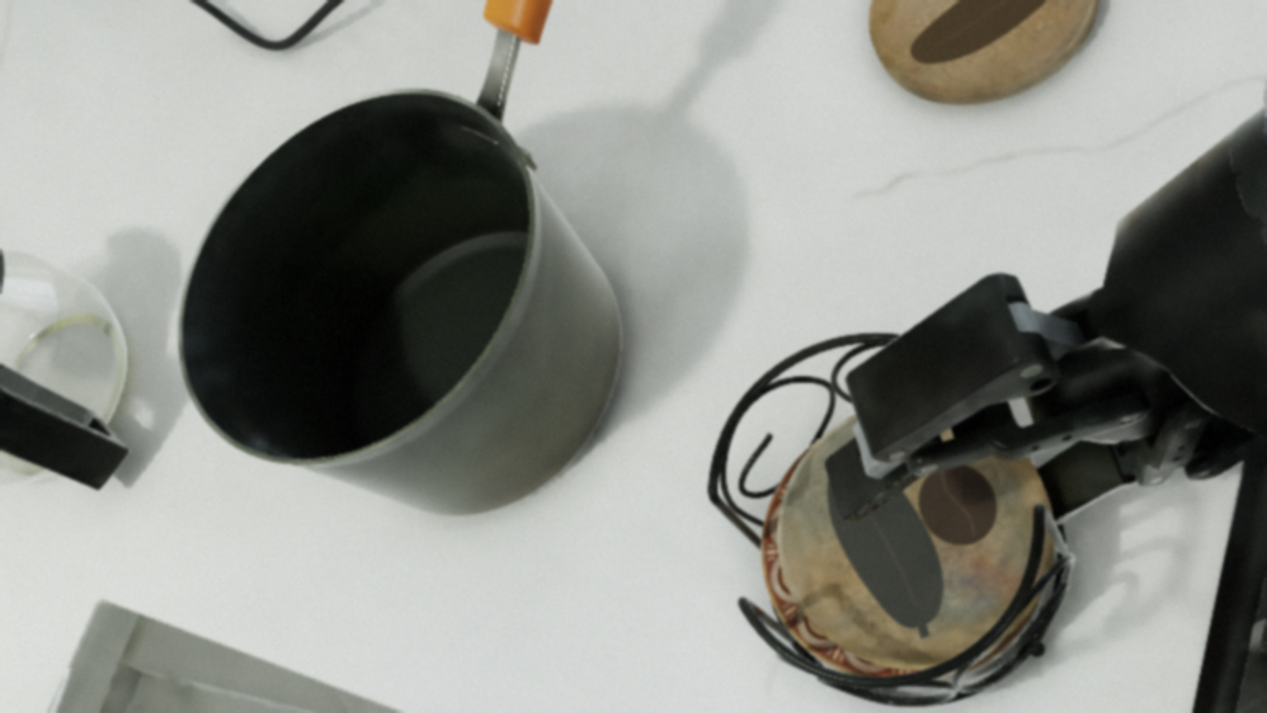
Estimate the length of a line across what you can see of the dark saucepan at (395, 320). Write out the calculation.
Actual span ≈ 18.5 cm
Opposite edges: (348, 100), (437, 514)
Apparent span = √((437 - 348)² + (514 - 100)²) = 423 px
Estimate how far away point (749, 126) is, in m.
0.595
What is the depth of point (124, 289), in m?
0.730
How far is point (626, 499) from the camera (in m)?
0.544
